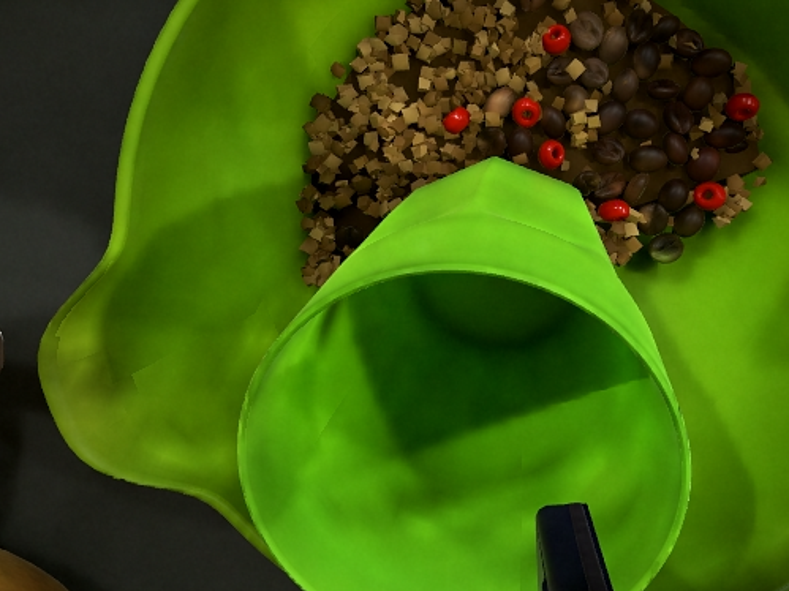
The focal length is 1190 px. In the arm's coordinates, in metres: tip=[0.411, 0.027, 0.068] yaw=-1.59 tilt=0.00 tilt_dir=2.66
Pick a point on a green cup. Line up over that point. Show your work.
Green cup: at (543, 395)
Spot straight below the gripper: (590, 310)
Gap right in the image ≈ -0.014 m
Gap up in the image ≈ -0.019 m
Image right, in the arm's axes = (cos(yaw), sin(yaw)) = (cos(-1.59), sin(-1.59)) = (-0.019, -1.000)
Image up, in the arm's axes = (-sin(yaw), cos(yaw)) = (1.000, -0.019)
Move = gap right × image right + gap up × image up = -0.014 × (-0.019, -1.000) + (-0.019) × (1.000, -0.019) = (-0.019, 0.014) m
Goal = tip + move = (0.411, 0.027) + (-0.019, 0.014) = (0.392, 0.041) m
Length of the move = √((-0.019)² + 0.014²) = 0.024 m
Already lined up (within 0.02 m)? 0.024 ≥ 0.02, so no
